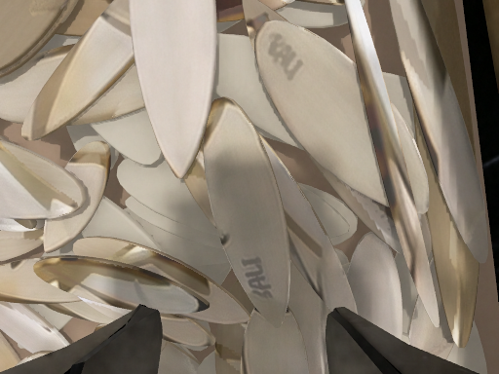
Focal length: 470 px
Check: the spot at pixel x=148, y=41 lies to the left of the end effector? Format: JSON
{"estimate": true}
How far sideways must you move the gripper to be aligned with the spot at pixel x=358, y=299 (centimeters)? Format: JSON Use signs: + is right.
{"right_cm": 4.5}
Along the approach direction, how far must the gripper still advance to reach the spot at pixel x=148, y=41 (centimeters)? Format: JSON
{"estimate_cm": 8.2}
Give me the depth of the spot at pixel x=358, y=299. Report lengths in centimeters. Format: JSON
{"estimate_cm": 18.5}
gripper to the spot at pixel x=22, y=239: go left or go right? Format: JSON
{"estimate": "left"}
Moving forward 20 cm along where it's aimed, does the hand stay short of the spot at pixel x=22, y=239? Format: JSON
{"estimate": false}
